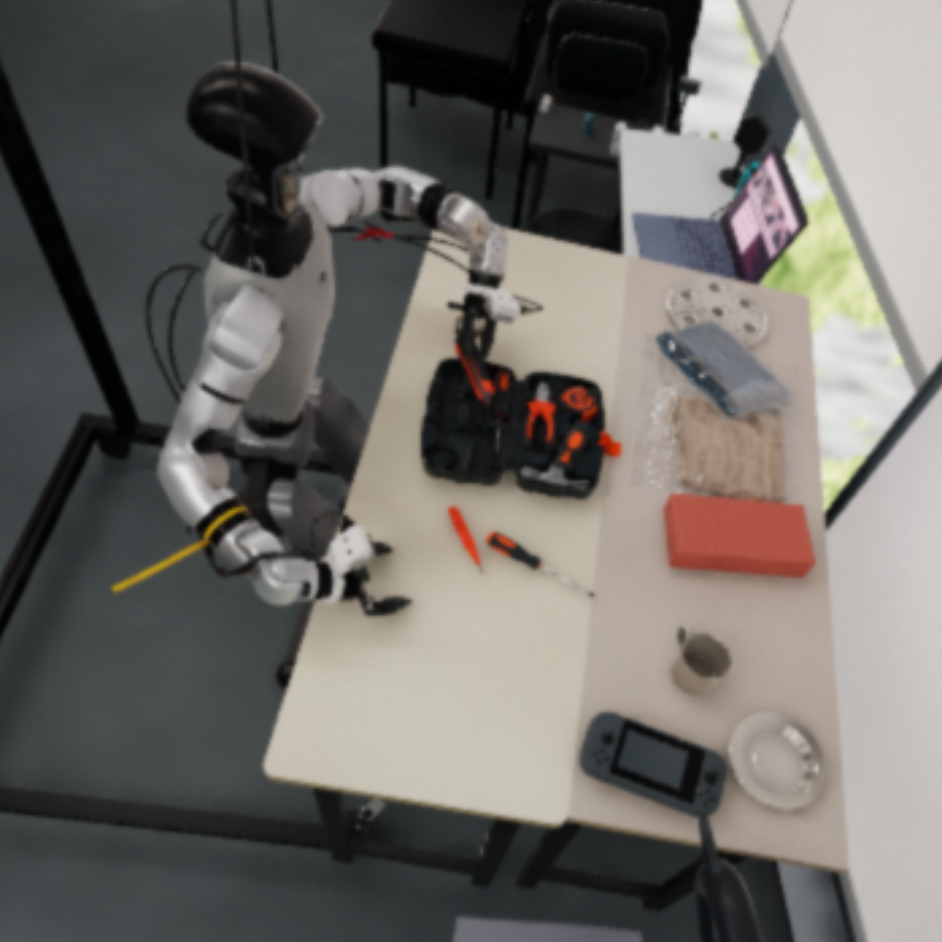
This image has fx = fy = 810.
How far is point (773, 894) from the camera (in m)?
1.812
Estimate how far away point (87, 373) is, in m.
2.253
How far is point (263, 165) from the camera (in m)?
0.907
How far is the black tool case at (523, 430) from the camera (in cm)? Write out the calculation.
Actual size ≈ 32.5 cm
Endpoints: (426, 415), (620, 445)
Size in pixels = √((620 − 426)² + (445 − 415)²) = 196 px
Depth = focal length × actual size ÷ size in pixels = 810 × 32.5 ÷ 196 = 134.3 cm
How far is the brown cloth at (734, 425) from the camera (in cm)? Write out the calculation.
Actual size ≈ 29.7 cm
Endpoints: (637, 411), (803, 436)
Size in pixels = √((803 − 637)² + (436 − 411)²) = 168 px
Depth = focal length × actual size ÷ size in pixels = 810 × 29.7 ÷ 168 = 143.2 cm
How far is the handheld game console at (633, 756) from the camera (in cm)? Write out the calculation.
Actual size ≈ 19.3 cm
Endpoints: (583, 737), (723, 791)
Size in pixels = √((723 − 583)² + (791 − 737)²) = 150 px
Depth = focal length × actual size ÷ size in pixels = 810 × 19.3 ÷ 150 = 104.2 cm
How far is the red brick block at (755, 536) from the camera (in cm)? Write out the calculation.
Actual size ≈ 22.8 cm
Endpoints: (666, 529), (809, 541)
Size in pixels = √((809 − 666)² + (541 − 529)²) = 144 px
Depth = focal length × actual size ÷ size in pixels = 810 × 22.8 ÷ 144 = 128.2 cm
